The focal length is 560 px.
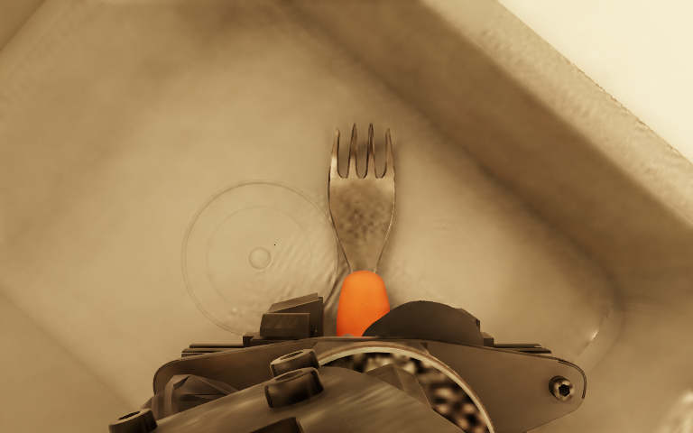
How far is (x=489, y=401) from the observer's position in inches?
5.18

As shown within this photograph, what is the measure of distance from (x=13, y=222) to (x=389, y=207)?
0.453 ft

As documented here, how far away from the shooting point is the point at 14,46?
7.84 inches

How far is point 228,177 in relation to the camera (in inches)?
8.06

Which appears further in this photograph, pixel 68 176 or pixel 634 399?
pixel 68 176

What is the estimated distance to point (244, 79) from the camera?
206 mm

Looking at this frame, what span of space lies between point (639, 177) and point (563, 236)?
64mm

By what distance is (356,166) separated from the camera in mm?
202

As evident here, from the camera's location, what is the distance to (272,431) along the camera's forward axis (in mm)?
57

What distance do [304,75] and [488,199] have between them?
3.22 inches

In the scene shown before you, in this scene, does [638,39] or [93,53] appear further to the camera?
[93,53]

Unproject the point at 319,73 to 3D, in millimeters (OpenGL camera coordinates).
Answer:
(-10, 53, -206)

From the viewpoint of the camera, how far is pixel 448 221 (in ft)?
0.669

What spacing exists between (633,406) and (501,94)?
93 mm

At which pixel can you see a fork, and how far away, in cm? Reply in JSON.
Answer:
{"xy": [367, 214], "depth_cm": 20.1}

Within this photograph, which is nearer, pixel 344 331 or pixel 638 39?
pixel 638 39

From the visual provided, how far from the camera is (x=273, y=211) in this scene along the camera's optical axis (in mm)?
204

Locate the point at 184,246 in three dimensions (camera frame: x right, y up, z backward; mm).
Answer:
(-59, -11, -204)
